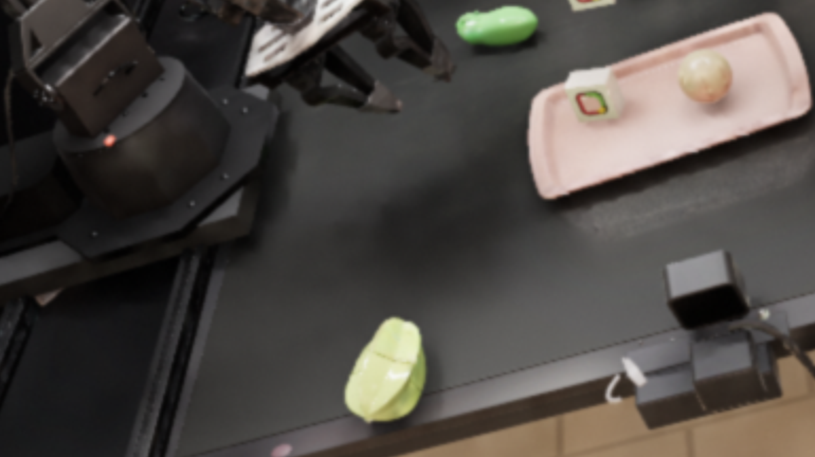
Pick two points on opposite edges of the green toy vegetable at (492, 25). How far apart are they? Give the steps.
Physical size ~ 7.5 cm
Endpoints: (457, 25), (537, 25)
Apparent size = 537 - 457 = 80 px
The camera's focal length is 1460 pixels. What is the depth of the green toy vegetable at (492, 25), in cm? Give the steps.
Distance from the camera = focal length * physical size / apparent size = 1460 * 7.5 / 80 = 136.9 cm
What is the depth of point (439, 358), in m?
1.026
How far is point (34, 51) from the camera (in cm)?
117.7
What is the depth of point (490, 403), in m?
0.978
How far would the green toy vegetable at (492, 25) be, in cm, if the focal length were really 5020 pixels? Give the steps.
Distance from the camera = focal length * physical size / apparent size = 5020 * 7.5 / 80 = 470.6 cm
